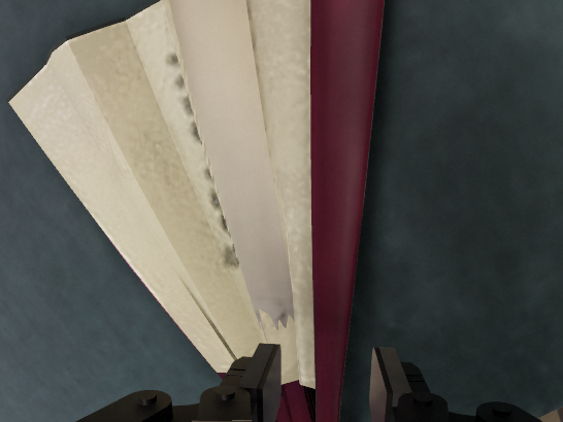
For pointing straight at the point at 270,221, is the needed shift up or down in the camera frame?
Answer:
up
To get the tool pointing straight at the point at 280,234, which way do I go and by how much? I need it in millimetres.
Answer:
left 20 millimeters and up 40 millimeters
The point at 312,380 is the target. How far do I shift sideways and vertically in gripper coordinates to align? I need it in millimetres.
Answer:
left 7 millimeters and down 32 millimeters
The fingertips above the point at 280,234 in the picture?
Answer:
nope
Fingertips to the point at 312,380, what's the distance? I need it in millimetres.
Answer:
79 millimeters
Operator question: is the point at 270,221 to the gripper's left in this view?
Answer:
yep
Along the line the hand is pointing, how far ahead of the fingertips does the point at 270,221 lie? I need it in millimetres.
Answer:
58 millimeters
